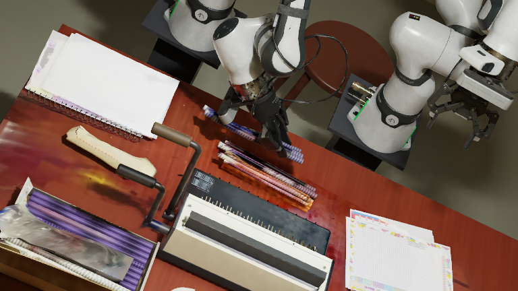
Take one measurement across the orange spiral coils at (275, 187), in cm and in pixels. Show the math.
Physical span ≈ 25.6 cm
Edge pixels: (217, 154), (310, 207)
Span in the image = √((310 - 217)² + (207 - 154)²) = 107 px
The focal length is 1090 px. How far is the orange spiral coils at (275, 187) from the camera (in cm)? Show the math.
Depth = focal length · physical span / span in the image = 1090 · 25.6 / 107 = 260.8 cm
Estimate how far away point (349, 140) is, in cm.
282.5
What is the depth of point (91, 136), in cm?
245.9
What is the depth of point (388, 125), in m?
2.774
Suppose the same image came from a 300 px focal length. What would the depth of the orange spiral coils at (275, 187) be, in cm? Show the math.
Depth = focal length · physical span / span in the image = 300 · 25.6 / 107 = 71.8 cm
